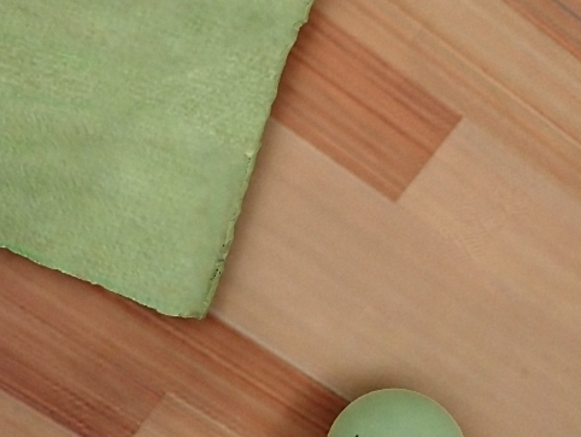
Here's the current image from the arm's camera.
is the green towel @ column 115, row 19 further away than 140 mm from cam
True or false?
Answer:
true
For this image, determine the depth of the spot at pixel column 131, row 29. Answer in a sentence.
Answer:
Its depth is about 201 mm.
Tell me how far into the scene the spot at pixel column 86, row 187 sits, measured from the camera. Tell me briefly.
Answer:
Around 214 mm.
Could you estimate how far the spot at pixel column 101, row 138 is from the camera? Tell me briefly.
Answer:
About 210 mm.
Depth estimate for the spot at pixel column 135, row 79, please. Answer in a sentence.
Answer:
The depth is 206 mm.
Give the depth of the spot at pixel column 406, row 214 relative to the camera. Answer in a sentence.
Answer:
I'd estimate 227 mm.
